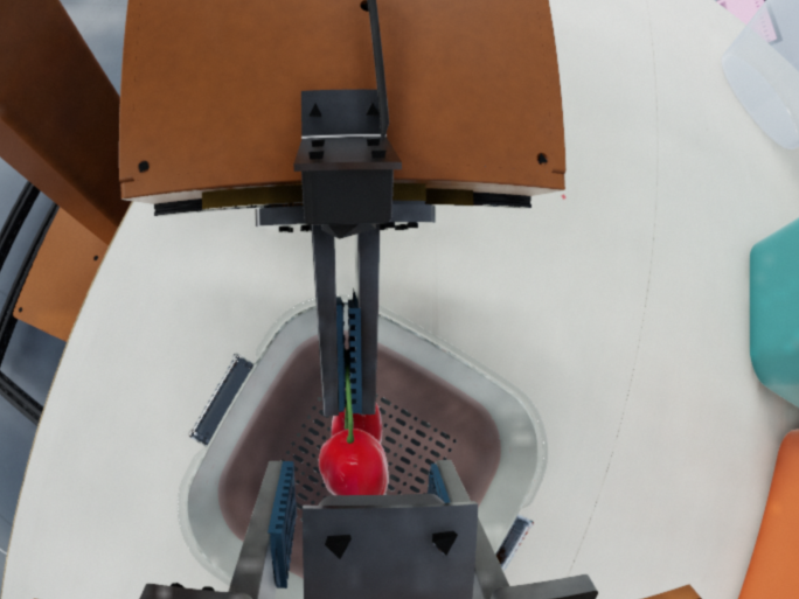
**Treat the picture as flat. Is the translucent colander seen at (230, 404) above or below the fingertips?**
Above

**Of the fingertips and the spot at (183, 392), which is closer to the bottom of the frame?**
The fingertips

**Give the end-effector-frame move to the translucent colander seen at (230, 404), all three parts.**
Left 5.8 cm, up 1.3 cm, forward 4.7 cm

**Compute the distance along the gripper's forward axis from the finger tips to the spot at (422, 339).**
Around 6.0 cm

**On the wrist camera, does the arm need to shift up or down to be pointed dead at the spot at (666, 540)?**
Down

